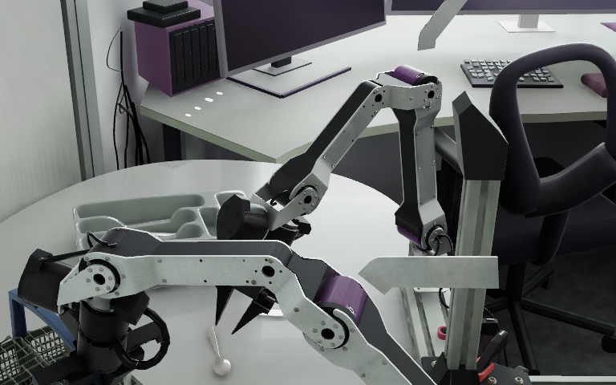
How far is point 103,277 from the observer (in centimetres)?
90.7

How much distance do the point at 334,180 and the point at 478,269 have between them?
116.9 centimetres

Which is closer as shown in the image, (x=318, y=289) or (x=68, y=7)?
(x=318, y=289)

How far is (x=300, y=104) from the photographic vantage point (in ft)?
7.855

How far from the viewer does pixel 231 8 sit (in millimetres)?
2248

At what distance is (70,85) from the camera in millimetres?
1844

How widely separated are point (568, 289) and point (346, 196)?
1.349 m

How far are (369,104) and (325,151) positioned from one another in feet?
0.315

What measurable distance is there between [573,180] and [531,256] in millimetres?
282

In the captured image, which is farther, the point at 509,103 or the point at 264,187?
the point at 509,103

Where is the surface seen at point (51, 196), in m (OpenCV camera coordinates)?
(-0.570, 0.008, 1.864)

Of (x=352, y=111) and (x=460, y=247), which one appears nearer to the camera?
(x=460, y=247)

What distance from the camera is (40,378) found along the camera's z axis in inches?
38.00

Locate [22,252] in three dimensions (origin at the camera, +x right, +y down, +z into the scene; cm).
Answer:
(-56.2, 11.7, 164.8)

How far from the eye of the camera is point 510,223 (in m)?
2.326

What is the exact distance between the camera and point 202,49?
2.460m

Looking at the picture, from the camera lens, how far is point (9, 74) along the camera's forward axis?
1739 millimetres

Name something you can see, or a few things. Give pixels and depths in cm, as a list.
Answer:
- silver teaspoon (220, 362): 133.0 cm
